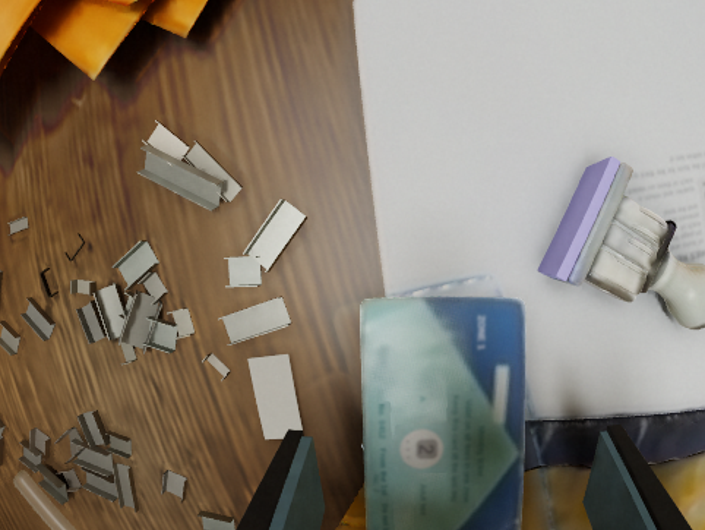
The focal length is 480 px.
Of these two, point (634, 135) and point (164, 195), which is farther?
point (164, 195)

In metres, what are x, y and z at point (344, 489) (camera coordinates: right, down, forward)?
(-0.006, 0.094, 0.186)

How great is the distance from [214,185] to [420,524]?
15.8cm

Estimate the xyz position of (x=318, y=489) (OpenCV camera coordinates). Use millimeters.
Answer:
(-11, 63, 123)

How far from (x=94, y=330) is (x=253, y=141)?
0.369 feet

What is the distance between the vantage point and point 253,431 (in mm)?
190

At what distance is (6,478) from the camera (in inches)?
8.52

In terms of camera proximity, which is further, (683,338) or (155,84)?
(155,84)

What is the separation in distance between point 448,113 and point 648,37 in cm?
9.6

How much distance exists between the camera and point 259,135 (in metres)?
0.182

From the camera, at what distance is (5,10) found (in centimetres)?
14.3

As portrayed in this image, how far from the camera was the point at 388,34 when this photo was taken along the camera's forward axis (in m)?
0.171

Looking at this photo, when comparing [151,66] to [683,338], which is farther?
[151,66]

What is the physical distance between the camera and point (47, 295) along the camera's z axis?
0.648ft

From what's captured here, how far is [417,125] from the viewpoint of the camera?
172 mm

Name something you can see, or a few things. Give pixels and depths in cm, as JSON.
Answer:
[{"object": "hand stamp", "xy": [615, 259], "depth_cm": 14.1}, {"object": "blue card", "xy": [432, 355], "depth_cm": 17.2}]

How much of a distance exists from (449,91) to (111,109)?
0.489 feet

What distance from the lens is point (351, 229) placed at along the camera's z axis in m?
0.179
